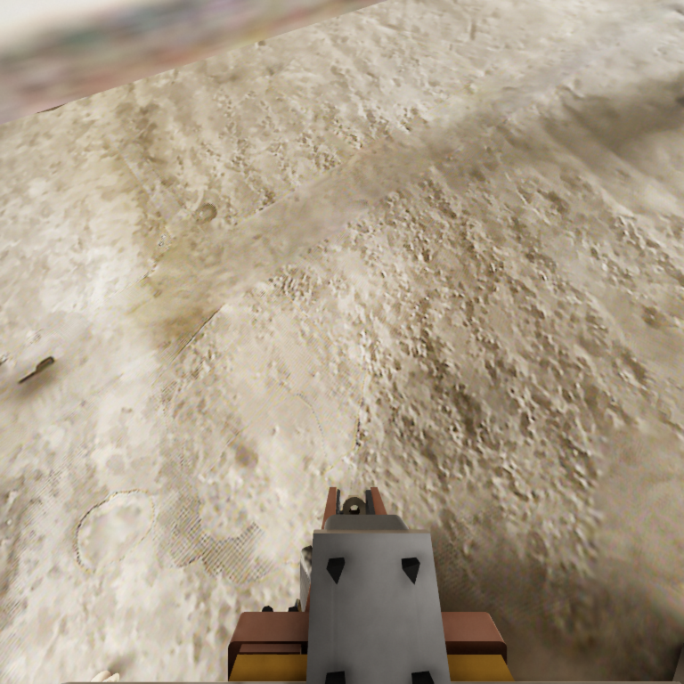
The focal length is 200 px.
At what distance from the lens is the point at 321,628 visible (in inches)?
1.61

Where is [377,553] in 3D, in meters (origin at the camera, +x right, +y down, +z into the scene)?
(0.008, 0.047, 0.045)

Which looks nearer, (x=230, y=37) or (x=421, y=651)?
(x=421, y=651)

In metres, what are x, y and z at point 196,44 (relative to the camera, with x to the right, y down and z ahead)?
(-0.046, -0.093, 0.064)

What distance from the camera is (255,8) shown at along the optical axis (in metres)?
0.066

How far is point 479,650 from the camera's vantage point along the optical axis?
0.179 ft

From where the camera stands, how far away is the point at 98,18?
0.172ft

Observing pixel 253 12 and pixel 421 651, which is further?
pixel 253 12

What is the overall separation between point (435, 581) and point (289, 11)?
172mm

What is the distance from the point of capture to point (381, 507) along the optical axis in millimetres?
106

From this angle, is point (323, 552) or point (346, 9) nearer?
point (323, 552)

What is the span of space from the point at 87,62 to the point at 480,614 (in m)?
0.192

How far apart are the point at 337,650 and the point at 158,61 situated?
157mm

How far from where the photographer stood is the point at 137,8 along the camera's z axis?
0.055m

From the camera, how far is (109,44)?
0.056 m

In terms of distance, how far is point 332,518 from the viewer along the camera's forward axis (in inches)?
2.32

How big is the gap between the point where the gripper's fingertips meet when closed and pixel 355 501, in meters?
0.005

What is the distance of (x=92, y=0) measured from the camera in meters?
0.051

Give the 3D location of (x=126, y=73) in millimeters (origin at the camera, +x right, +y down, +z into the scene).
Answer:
(-64, -80, 60)

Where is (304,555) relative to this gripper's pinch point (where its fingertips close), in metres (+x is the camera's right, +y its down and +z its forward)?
(-0.033, 0.047, 0.019)

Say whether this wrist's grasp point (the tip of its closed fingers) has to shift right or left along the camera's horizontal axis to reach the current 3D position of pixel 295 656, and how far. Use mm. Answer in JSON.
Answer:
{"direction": "left", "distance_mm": 19}

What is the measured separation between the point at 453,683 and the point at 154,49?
0.184 m

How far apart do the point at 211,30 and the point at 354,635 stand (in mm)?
164

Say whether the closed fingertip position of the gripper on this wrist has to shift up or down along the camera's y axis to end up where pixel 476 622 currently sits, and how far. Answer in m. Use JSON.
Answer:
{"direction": "up", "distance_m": 0.019}
